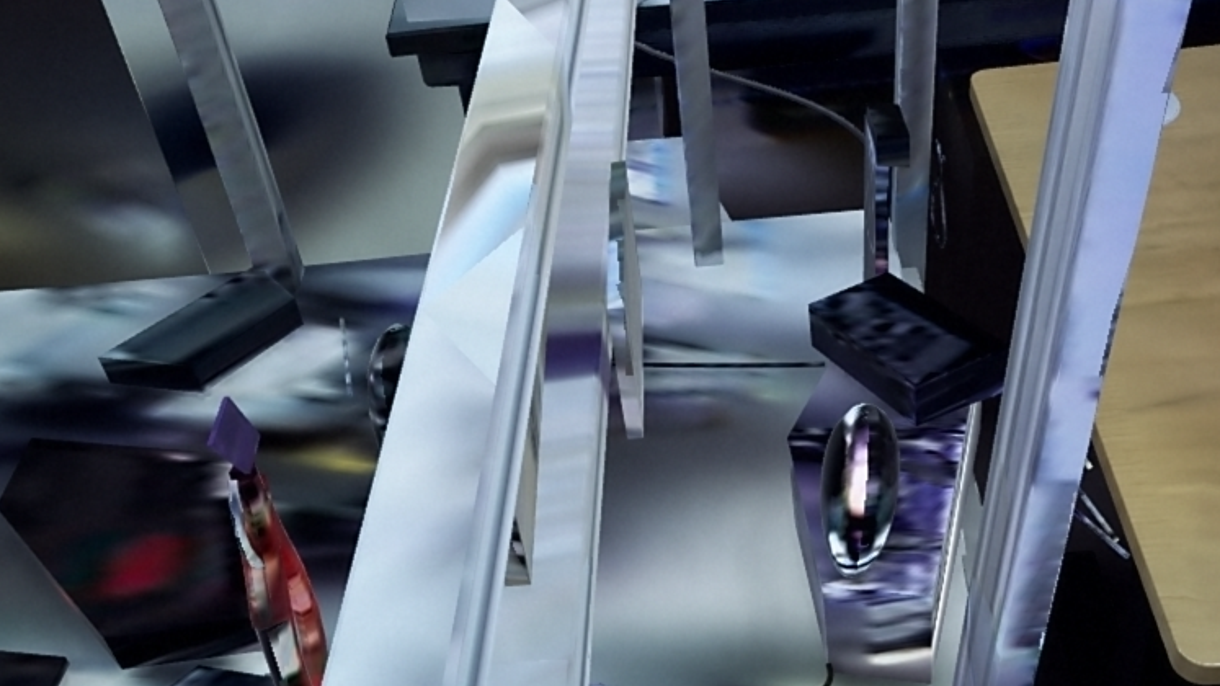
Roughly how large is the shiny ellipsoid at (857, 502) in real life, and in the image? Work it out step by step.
True size ≈ 12.9 cm
Endpoints: (850, 576), (867, 403)
Size in the image = sqrt((867 - 850)^2 + (576 - 403)^2) = 174 px
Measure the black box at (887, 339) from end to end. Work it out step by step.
True size ≈ 15.7 cm
Endpoints: (821, 298), (984, 399)
Size in the image = sqrt((984 - 821)^2 + (399 - 298)^2) = 192 px
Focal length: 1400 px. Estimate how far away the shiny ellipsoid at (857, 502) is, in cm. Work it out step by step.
Depth = focal length * true size / size in the image = 1400 * 12.9 / 174 = 103.8 cm
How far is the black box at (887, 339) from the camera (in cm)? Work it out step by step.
Depth = focal length * true size / size in the image = 1400 * 15.7 / 192 = 114.5 cm
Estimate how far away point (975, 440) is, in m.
1.22
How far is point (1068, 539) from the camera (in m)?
1.98
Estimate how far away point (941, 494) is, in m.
1.07
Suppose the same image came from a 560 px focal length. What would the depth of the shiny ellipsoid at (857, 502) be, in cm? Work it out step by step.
Depth = focal length * true size / size in the image = 560 * 12.9 / 174 = 41.5 cm
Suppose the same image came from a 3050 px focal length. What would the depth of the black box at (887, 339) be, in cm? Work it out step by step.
Depth = focal length * true size / size in the image = 3050 * 15.7 / 192 = 249.4 cm
